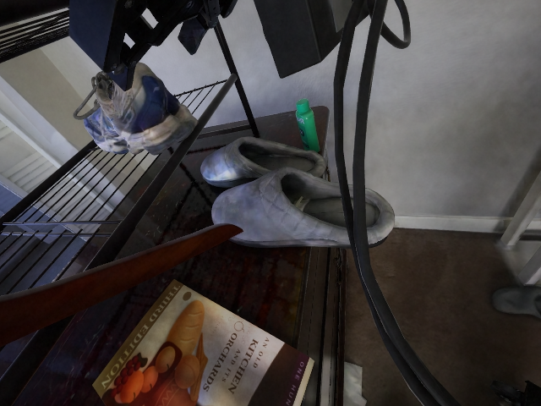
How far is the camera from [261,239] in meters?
0.311

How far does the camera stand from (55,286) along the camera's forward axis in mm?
141

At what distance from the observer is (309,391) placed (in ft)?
1.257

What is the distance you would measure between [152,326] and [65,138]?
3.911ft

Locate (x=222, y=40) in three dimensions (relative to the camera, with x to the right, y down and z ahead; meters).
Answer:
(-0.093, -0.311, 0.428)

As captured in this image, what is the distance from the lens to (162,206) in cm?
47.4

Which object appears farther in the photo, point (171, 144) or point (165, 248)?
point (171, 144)

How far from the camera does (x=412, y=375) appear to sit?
0.065m

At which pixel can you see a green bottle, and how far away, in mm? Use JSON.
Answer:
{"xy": [308, 140], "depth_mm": 424}

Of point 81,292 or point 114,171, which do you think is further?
point 114,171

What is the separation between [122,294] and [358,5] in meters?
0.432

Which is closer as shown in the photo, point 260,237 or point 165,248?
point 165,248

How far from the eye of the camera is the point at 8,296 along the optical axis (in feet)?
0.423

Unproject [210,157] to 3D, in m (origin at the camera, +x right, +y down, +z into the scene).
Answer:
(-0.120, -0.089, 0.440)

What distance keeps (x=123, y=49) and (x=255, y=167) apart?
0.238m

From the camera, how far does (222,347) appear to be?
229 mm

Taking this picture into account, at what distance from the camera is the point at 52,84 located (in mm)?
956

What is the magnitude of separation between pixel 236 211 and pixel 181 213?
18.0cm
